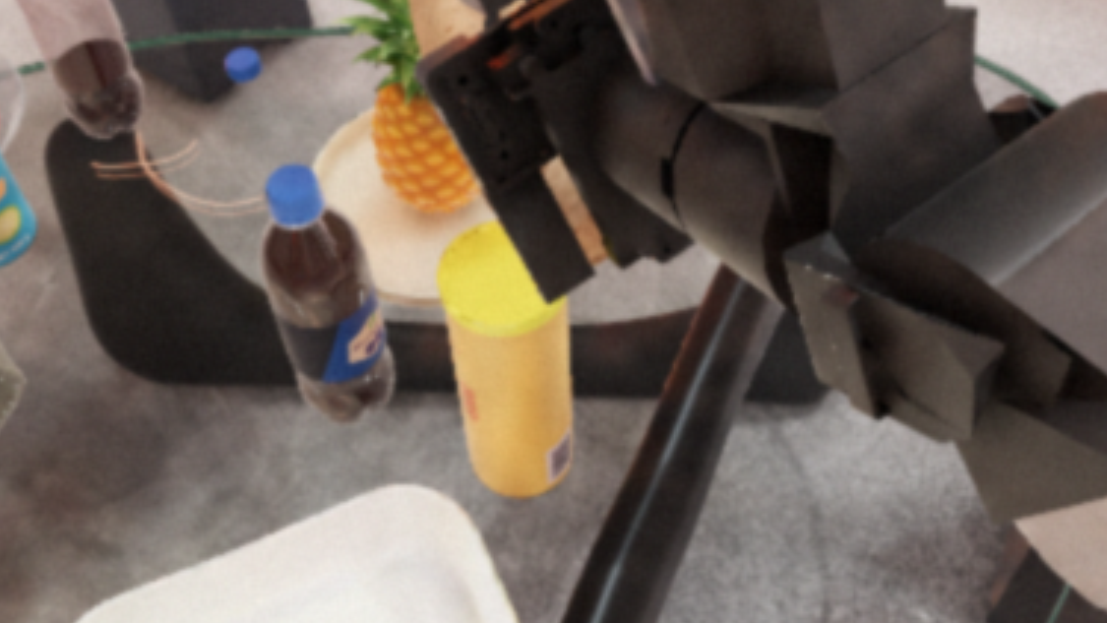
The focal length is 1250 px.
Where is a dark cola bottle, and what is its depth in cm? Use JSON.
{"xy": [326, 305], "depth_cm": 72.5}
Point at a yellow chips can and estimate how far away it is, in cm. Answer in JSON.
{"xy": [497, 403], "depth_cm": 70.7}
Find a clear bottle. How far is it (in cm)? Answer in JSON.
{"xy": [75, 39], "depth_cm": 94.6}
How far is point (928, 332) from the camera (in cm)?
24.5
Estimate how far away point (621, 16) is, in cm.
35.5
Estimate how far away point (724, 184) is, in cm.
31.9
